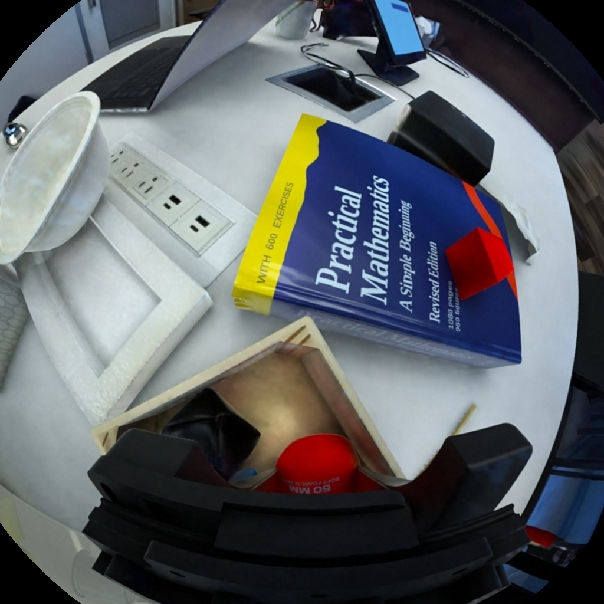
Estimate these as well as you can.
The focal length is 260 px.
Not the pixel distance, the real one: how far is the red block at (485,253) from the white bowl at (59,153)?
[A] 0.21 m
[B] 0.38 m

B

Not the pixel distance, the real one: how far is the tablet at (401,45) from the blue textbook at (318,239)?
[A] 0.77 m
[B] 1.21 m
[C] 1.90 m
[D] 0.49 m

D

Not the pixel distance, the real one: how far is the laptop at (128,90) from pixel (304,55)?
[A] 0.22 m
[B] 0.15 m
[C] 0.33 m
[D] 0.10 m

C

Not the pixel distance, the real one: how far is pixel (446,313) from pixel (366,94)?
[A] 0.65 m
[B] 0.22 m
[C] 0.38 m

C

